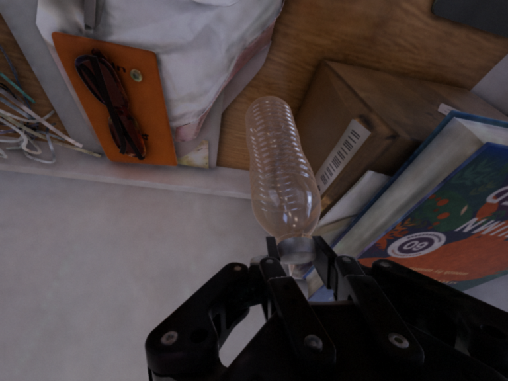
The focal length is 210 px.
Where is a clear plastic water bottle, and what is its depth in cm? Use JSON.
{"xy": [286, 217], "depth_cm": 15.4}
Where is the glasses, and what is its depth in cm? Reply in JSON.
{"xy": [97, 81], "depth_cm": 21.2}
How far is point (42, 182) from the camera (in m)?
0.30
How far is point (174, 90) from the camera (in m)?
0.25
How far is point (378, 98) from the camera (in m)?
0.17
